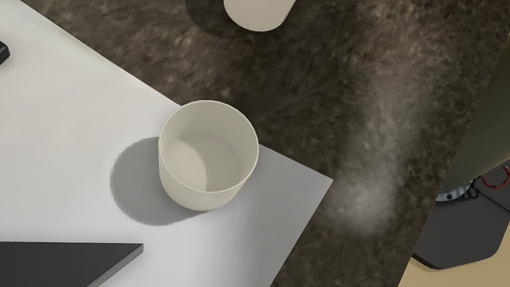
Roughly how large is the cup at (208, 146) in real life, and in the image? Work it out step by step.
Physical span: about 6.2 cm
Edges: (206, 100), (211, 209)
Apparent span = sqrt((211 - 206)^2 + (209 - 100)^2) = 109 px
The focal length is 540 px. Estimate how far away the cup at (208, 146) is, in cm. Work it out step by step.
Depth = focal length * physical span / apparent span = 540 * 6.2 / 109 = 30.7 cm
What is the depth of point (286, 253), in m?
0.313
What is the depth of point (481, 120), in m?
0.929
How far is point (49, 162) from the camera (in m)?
0.306
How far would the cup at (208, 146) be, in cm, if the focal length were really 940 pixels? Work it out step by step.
Depth = focal length * physical span / apparent span = 940 * 6.2 / 109 = 53.5 cm
